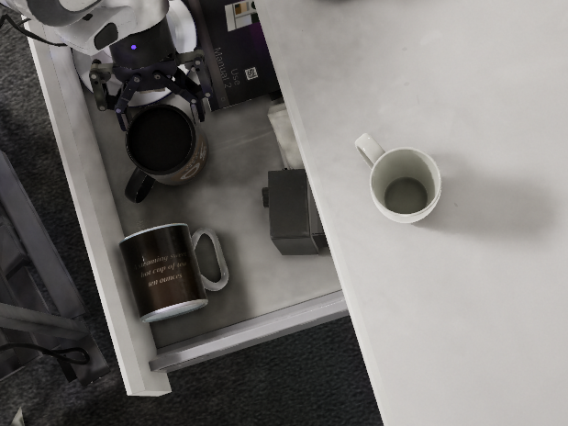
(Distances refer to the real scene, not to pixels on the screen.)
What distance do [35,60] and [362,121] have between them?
1.346ft

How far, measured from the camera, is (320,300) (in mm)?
1355

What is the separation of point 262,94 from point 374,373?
0.432 metres

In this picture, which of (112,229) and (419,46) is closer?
(419,46)

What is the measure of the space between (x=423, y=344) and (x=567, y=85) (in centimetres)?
31.7

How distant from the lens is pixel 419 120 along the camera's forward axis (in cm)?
118.7

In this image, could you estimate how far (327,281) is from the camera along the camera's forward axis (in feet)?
4.479

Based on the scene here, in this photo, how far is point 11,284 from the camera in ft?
6.708

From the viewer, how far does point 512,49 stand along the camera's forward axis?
118.9 cm

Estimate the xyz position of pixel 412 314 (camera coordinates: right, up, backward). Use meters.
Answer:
(0.136, -0.107, -1.153)

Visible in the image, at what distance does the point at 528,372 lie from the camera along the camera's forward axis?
1.130 meters

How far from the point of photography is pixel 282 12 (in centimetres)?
122.4

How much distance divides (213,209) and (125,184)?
12.1cm

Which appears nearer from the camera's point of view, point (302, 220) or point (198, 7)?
point (302, 220)

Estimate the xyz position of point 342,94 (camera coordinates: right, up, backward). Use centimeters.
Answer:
(6.4, 13.0, -120.1)

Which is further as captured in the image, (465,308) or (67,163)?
(67,163)

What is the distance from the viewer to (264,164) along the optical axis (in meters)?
1.399
